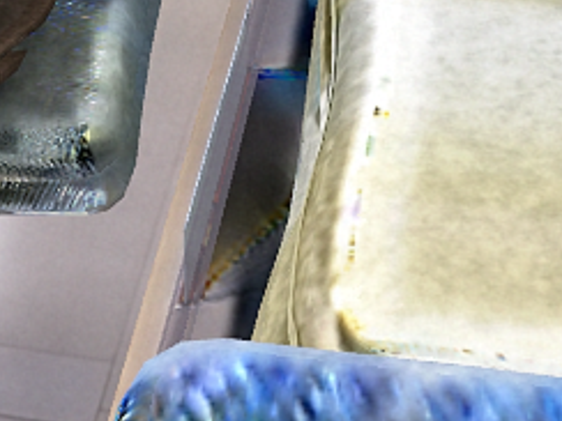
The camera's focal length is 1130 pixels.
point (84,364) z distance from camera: 1.955 m
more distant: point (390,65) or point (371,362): point (390,65)
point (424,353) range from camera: 0.203 m
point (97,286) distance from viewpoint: 2.069 m
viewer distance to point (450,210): 0.223 m
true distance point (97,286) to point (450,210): 1.888 m
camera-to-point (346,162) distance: 0.233 m
